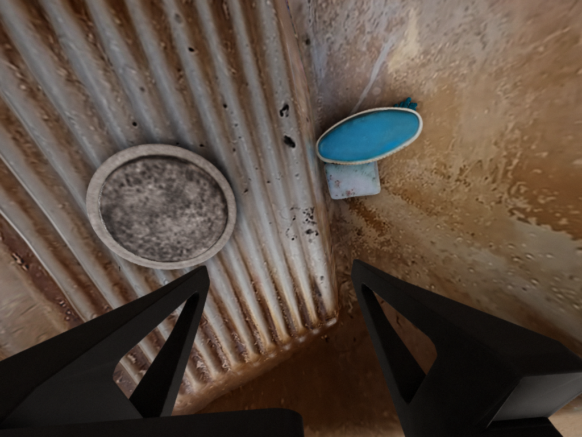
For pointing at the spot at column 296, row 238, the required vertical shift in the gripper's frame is down.
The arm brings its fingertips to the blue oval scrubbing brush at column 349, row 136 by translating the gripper 0.093 m to the right, 0.072 m up and 0.171 m forward.
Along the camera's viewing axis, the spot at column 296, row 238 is 0.199 m out.
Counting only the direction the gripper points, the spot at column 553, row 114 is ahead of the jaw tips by 0.101 m.
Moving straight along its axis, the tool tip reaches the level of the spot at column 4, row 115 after 0.048 m.
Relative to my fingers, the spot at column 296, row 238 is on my right.
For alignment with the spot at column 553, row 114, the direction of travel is right.
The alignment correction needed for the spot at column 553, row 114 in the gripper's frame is 0.269 m to the right and 0.093 m up.
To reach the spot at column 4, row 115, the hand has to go left.
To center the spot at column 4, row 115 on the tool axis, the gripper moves 0.166 m to the left and 0.086 m up.
